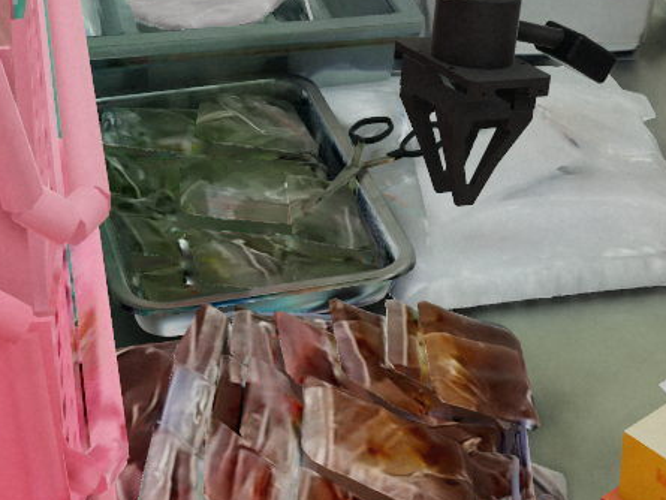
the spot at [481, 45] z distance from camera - 1018 mm
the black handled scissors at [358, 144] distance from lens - 1229 mm
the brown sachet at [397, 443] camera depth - 927 mm
